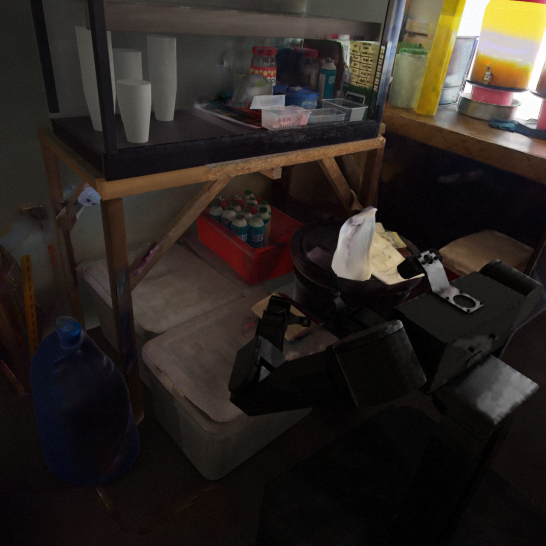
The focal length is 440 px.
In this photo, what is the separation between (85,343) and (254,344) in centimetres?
54.5

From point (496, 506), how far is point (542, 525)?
0.105 meters

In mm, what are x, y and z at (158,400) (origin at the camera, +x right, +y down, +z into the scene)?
(-373, 415, 1442)

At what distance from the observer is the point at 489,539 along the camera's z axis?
3.420 feet

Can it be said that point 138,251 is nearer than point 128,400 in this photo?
No

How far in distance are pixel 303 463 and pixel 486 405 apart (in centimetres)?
57.6

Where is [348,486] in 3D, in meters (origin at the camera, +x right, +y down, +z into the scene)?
(0.192, 0.541, 1.125)

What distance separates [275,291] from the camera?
179.3 centimetres

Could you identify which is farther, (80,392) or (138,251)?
(138,251)

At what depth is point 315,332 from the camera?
4.896ft

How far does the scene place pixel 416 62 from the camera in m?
2.051

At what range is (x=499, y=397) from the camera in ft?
2.525

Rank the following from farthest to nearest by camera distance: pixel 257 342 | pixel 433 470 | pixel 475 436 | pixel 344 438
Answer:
pixel 344 438 > pixel 257 342 > pixel 433 470 > pixel 475 436

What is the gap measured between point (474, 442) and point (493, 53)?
1870 mm

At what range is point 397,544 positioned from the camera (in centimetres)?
101.4

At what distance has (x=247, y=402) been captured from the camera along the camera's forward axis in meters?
0.957

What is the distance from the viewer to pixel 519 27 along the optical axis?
190.1 cm
